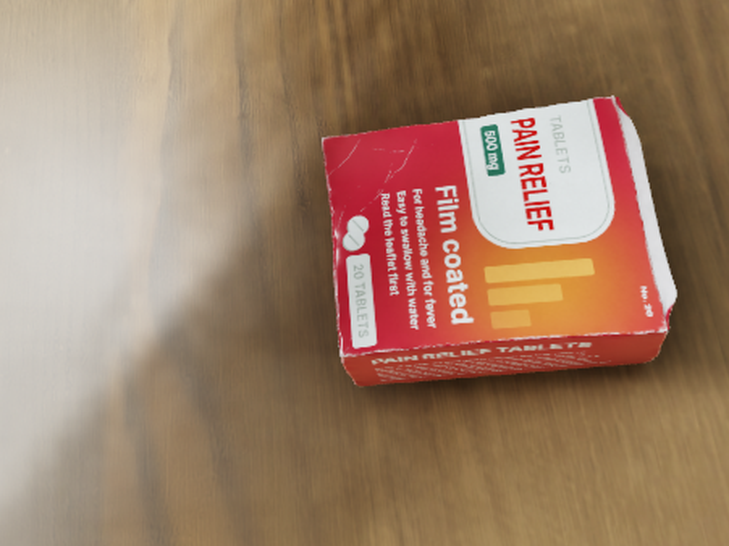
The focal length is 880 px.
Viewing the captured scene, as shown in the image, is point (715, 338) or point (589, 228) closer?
point (589, 228)

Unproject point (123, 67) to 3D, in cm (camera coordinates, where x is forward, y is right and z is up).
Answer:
(32.4, -9.2, 7.9)

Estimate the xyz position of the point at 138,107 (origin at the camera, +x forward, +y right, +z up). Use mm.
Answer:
(316, -84, 62)

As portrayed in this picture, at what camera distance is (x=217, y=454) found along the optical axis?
268 mm

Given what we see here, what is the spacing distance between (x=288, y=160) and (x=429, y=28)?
6.9 cm

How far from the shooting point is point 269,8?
1.058 ft

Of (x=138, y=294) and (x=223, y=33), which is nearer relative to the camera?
(x=138, y=294)

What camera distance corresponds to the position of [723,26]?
29.2 cm

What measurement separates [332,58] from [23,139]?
0.121m

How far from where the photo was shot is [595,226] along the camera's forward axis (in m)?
0.239

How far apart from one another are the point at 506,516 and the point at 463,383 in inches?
1.49

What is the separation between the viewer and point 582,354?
246mm

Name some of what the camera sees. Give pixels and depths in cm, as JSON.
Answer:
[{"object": "red medicine box", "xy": [553, 281], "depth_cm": 23.5}]

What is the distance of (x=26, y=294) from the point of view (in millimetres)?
296

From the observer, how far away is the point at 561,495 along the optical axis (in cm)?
25.0

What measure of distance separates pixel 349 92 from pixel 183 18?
0.077 m

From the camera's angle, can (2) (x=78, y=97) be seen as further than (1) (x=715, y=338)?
Yes

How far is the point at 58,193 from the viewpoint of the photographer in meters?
0.309
